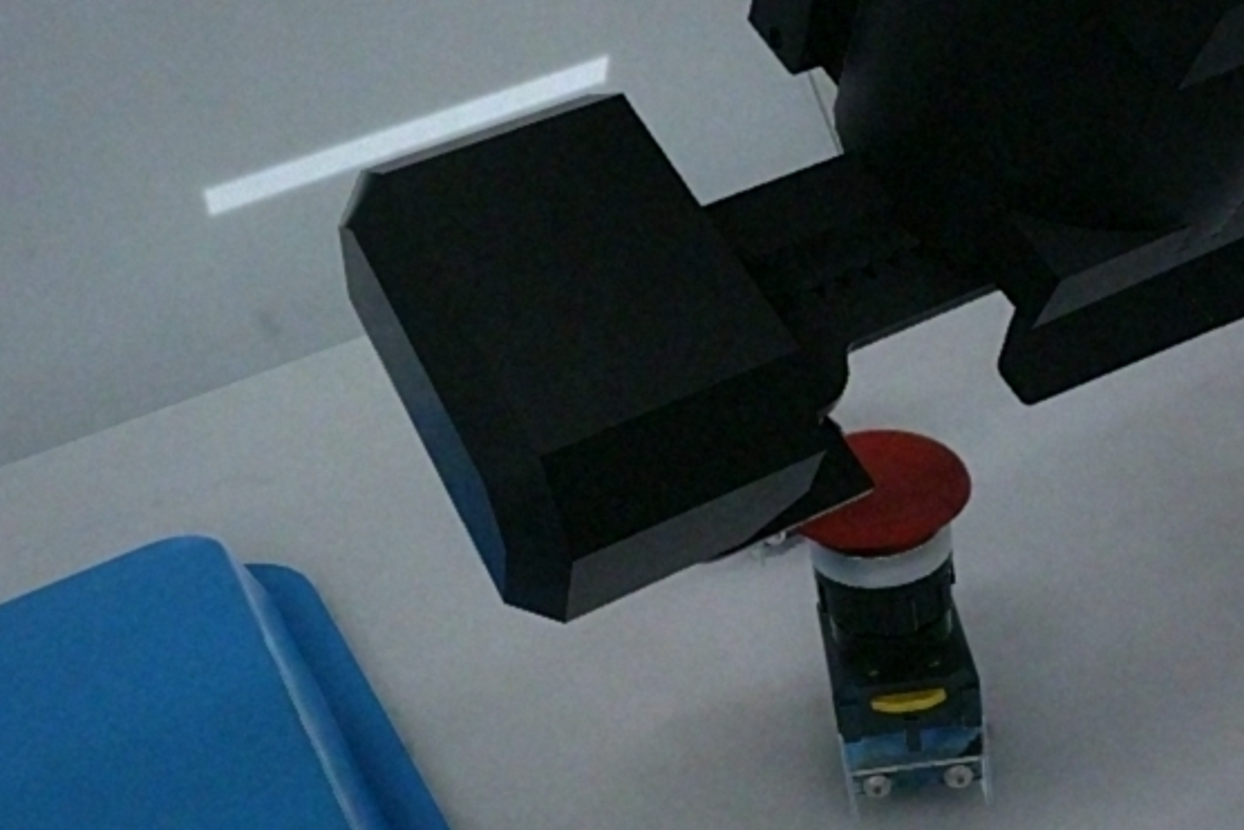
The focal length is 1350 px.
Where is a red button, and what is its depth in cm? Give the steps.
Pixel: (909, 676)
Edge pixels: (876, 429), (901, 789)
Span in pixels = sqrt((901 - 876)^2 + (789 - 429)^2) = 361 px
Physical span ≈ 8.1 cm
Depth = focal length * physical span / span in pixels = 1350 * 8.1 / 361 = 30.3 cm
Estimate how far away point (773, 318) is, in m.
0.157
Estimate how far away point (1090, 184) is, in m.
0.155
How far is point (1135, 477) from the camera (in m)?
0.390
